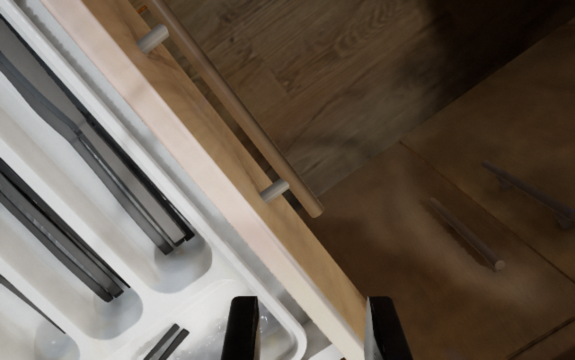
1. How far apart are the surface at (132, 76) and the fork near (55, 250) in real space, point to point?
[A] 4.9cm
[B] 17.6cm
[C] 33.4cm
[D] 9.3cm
B
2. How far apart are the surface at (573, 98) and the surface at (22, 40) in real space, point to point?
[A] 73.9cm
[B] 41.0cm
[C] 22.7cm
A
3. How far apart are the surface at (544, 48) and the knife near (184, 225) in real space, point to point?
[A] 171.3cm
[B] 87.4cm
B
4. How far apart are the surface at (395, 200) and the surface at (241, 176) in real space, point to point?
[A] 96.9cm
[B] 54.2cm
B
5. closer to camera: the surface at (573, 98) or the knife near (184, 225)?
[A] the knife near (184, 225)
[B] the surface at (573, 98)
A
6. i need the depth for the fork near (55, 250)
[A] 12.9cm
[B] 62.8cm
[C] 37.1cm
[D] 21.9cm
C
